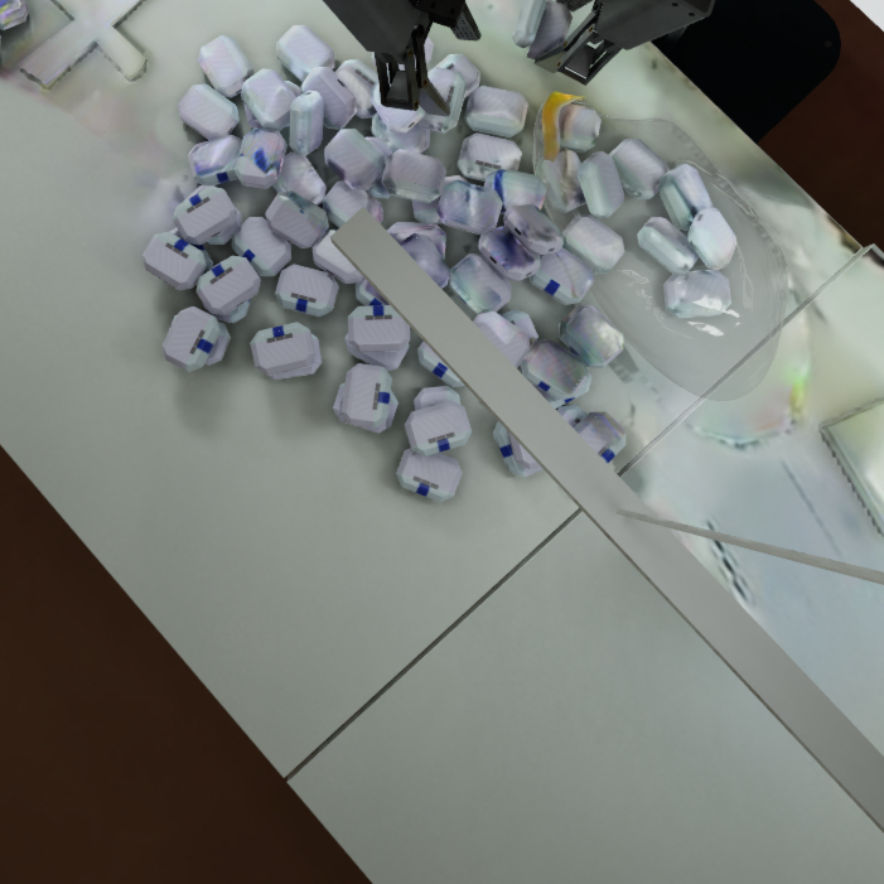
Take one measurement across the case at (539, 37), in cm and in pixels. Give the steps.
Real size ≈ 5.9 cm
Edge pixels: (532, 59), (551, 0)
Apparent size = √((551 − 532)² + (59 − 0)²) = 62 px
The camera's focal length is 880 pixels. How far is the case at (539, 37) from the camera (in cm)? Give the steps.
Depth = focal length × real size ÷ apparent size = 880 × 5.9 ÷ 62 = 83.7 cm
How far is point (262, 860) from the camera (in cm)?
153.8
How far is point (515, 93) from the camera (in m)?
0.860
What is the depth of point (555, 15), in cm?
85.5
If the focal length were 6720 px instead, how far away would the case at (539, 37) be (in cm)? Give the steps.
Depth = focal length × real size ÷ apparent size = 6720 × 5.9 ÷ 62 = 639.5 cm
